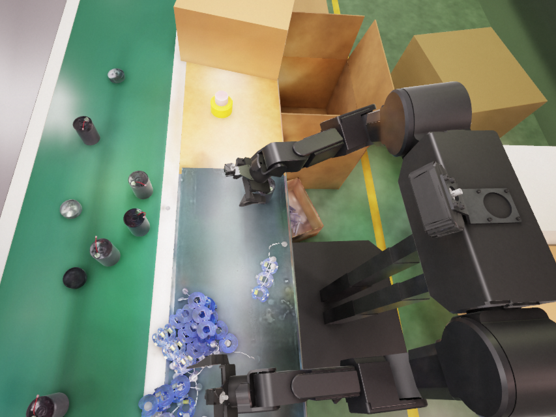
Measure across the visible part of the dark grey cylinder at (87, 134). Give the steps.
Real size ≈ 9.6 cm
Opposite edges: (78, 117), (93, 144)
Apparent size = √((93 - 78)² + (144 - 117)²) = 31 px
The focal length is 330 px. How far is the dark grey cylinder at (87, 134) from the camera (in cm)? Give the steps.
Depth = focal length · real size / apparent size = 330 · 9.6 / 31 = 102.2 cm
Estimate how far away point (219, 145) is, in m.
1.14
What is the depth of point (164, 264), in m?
0.95
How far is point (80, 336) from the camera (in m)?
0.86
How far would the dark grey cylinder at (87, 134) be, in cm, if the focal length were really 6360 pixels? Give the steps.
Depth = focal length · real size / apparent size = 6360 · 9.6 / 31 = 1969.5 cm
